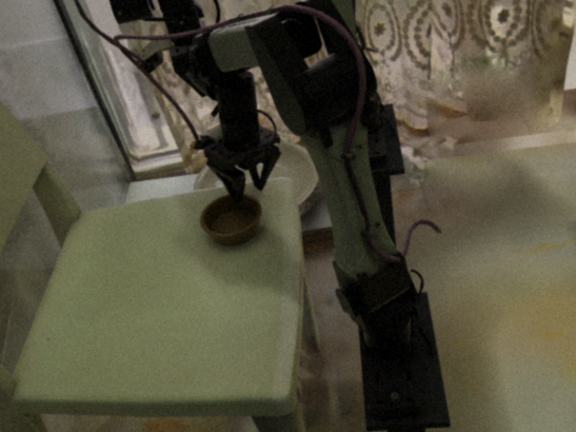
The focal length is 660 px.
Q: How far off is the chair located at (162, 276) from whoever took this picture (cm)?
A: It's roughly 100.0 centimetres from the lens.
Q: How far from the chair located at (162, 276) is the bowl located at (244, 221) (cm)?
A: 15.8 centimetres
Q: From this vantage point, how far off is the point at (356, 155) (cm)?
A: The camera is 71.4 centimetres from the point at (356, 155).
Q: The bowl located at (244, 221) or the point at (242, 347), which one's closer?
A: Closer: the point at (242, 347)
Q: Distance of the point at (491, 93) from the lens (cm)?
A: Close to 162.9 centimetres.
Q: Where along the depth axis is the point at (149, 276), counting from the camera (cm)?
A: About 100.5 centimetres.
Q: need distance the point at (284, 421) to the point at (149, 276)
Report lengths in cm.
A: approx 30.7 centimetres
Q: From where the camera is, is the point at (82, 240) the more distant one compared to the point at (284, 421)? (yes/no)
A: yes
